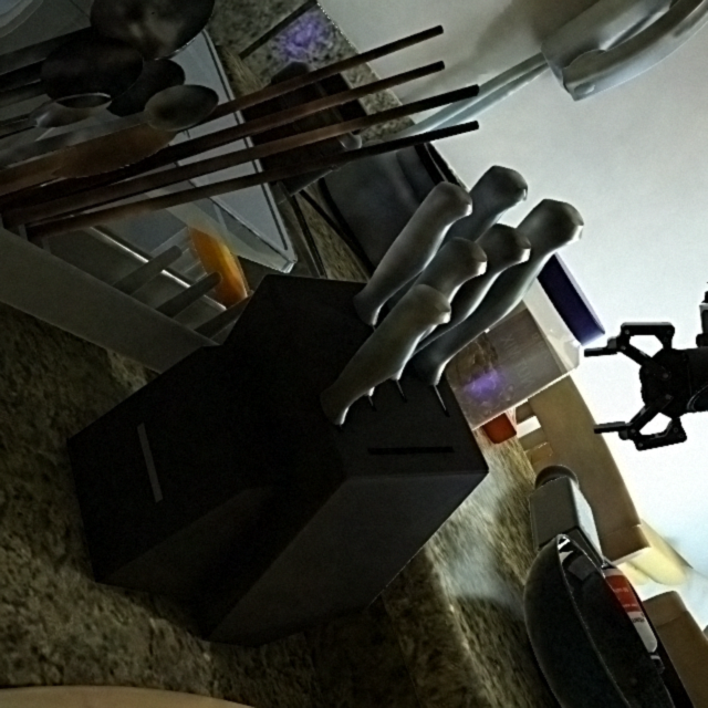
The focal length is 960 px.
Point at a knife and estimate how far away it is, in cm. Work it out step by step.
Location: (394, 344)
Edge pixels: (367, 338), (399, 370)
Apparent size = sqrt((399 - 367)**2 + (370 - 338)**2) = 45 px
Physical size ~ 2.2 cm
Distance from the camera = focal length * physical size / apparent size = 960 * 2.2 / 45 = 46.9 cm
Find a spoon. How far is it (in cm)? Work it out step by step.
Location: (105, 54)
Edge pixels: (71, 41), (71, 108)
Apparent size = 108 - 41 = 67 px
Physical size ~ 3.0 cm
Distance from the camera = focal length * physical size / apparent size = 960 * 3.0 / 67 = 43.0 cm
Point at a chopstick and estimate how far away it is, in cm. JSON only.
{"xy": [154, 205], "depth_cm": 50.0}
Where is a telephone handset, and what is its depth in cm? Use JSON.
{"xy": [584, 79], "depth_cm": 112.0}
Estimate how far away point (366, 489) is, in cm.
48.6
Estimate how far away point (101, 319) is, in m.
0.546
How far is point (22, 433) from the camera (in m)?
0.547
